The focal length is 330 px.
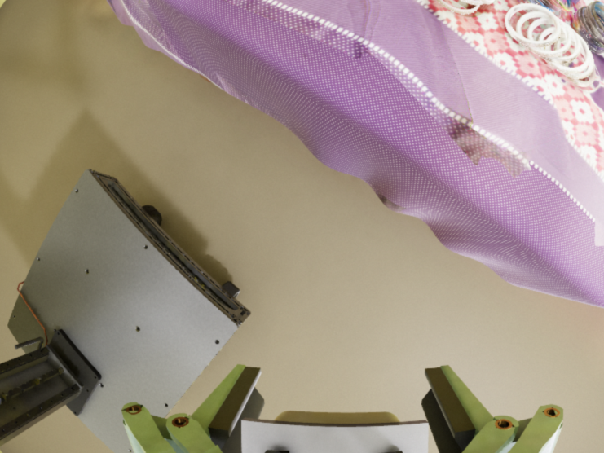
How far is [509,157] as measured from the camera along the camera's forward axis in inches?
10.82

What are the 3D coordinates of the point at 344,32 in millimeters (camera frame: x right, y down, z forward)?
(38, -195, 288)

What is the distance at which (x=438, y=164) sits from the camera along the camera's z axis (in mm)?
287

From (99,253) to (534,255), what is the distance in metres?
0.824

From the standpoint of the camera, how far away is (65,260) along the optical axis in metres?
0.678

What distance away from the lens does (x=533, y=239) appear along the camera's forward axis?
27.7cm

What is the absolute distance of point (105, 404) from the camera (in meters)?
0.660

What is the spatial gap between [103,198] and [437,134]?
715 millimetres

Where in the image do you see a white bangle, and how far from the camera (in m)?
(550, 41), 0.245 m

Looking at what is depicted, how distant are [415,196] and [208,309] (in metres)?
0.475

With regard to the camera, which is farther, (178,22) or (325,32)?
(178,22)

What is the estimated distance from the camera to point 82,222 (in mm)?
678

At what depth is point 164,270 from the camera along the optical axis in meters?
0.662

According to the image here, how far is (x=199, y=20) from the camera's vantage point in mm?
313

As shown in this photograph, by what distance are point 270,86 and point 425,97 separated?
0.189 m

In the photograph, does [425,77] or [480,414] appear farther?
[425,77]

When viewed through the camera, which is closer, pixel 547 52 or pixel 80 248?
pixel 547 52

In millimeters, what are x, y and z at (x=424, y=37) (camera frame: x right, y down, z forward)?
(122, -197, 284)
